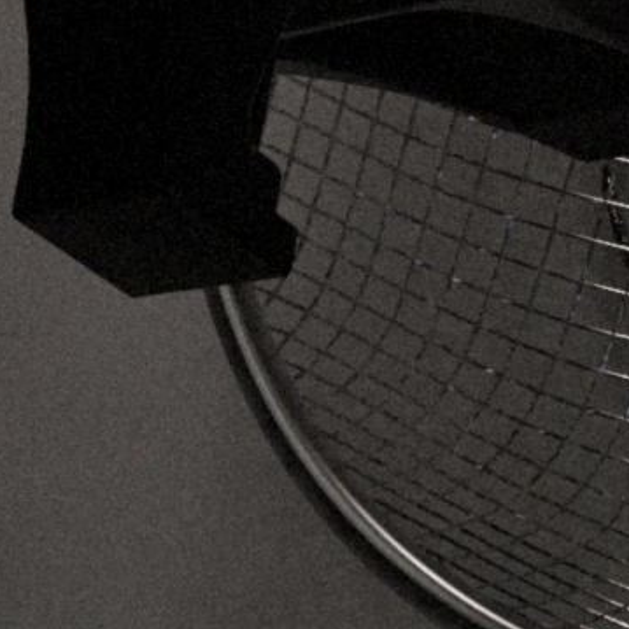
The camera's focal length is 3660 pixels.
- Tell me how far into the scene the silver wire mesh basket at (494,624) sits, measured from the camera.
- about 46.4 centimetres
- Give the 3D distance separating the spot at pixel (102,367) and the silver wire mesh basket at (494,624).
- about 12.5 centimetres
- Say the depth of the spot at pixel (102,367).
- about 57.1 centimetres
